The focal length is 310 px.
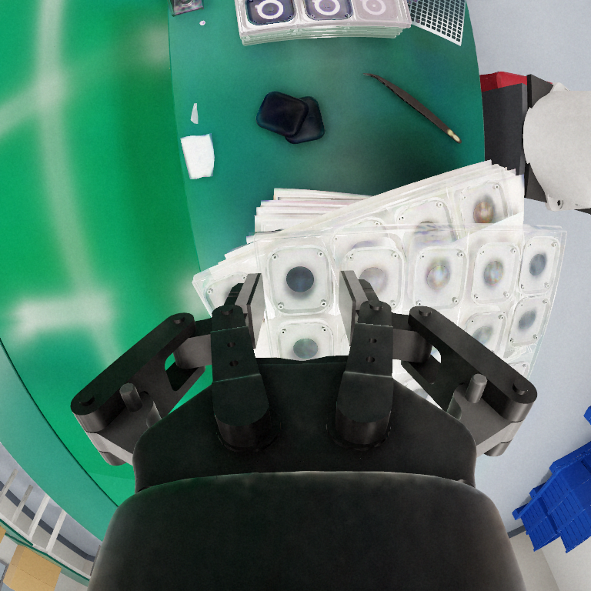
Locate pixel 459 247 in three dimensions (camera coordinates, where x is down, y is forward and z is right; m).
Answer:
(-0.028, 0.157, 0.094)

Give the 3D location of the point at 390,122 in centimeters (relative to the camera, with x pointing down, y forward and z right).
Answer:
(-18.2, 27.8, 10.0)

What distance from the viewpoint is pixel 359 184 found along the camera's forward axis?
0.306 m

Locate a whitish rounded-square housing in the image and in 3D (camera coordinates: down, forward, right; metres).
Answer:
(297, 282), at (-0.007, 0.174, 0.001)

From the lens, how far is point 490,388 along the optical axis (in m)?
0.072

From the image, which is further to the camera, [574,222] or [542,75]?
[574,222]

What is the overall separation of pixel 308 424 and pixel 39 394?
649 mm

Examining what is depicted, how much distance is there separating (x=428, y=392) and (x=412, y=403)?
3.8cm

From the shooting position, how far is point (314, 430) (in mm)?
65

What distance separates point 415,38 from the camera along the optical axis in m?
0.234

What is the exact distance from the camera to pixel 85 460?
521 millimetres

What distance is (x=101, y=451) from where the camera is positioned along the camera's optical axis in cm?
7.1

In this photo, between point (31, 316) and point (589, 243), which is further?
point (589, 243)

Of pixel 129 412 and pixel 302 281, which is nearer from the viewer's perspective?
pixel 129 412

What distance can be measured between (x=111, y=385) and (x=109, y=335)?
14.63 inches

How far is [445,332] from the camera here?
0.096 m

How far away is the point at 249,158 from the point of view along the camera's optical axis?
291 millimetres

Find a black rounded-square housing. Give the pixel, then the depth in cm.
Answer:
(272, 118), 26.4 cm

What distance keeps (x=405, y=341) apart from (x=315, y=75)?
0.928 ft

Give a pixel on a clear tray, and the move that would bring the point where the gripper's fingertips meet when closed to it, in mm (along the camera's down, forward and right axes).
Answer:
(366, 29), offset (-260, 61, 67)
